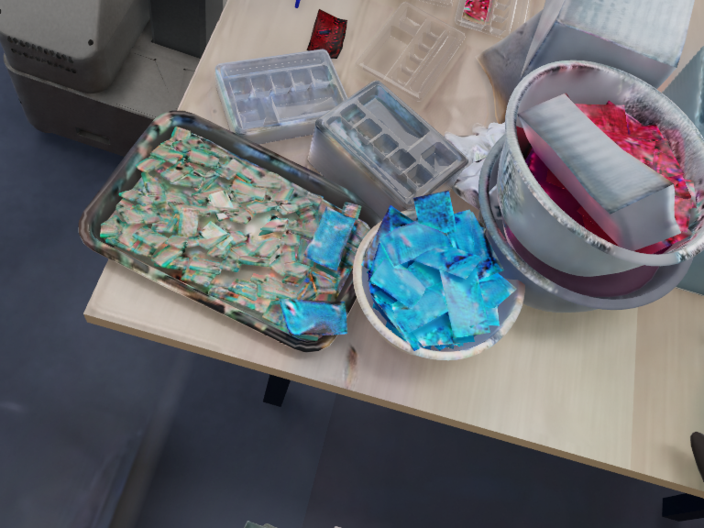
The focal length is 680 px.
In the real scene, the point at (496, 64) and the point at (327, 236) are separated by three hundred sixty-nine millimetres, point to point.
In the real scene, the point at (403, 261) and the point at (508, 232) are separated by one hundred twenty-nine millimetres, point to point.
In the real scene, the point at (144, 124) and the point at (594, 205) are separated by one thousand fifty millimetres, point to point.
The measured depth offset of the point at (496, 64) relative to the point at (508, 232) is one hundred eighty-six millimetres.
